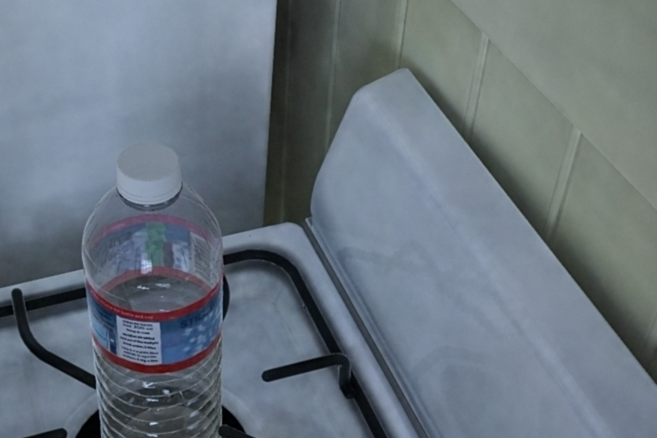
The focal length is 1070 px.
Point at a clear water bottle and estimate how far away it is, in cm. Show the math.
Pixel: (141, 409)
Edge pixels: (92, 337), (221, 331)
Apparent size = sqrt((221 - 92)**2 + (337 - 331)**2) = 129 px
True size ~ 6.1 cm
Depth = focal length * true size / apparent size = 1070 * 6.1 / 129 = 50.6 cm
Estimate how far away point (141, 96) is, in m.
0.662
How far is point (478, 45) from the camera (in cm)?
58.0
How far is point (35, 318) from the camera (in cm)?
65.0
